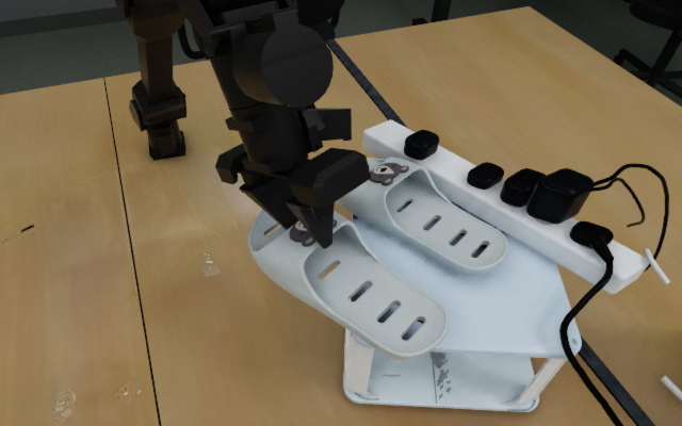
Euclidean distance the small black charger at pixel column 413, row 144 to the angled black plug at pixel column 590, row 238 = 23.5 centimetres
Euclidean distance the large black charger at pixel column 556, row 187 to pixel column 392, row 105 = 57.1 centimetres
Euclidean distance pixel column 389, row 135 to pixel column 579, row 153 = 49.6 centimetres
Euclidean distance pixel column 99, row 105 to pixel column 617, row 404 = 105.4 centimetres
Euclidean distance pixel column 530, row 290 to pixel column 294, row 108 = 33.2 centimetres
the small black charger at pixel column 413, row 144 z-depth = 63.1 centimetres
range delta pixel column 99, row 105 minus the large black charger at pixel column 556, row 187 = 47.9 centimetres
depth to the angled black plug at pixel column 590, row 238 = 54.5 centimetres
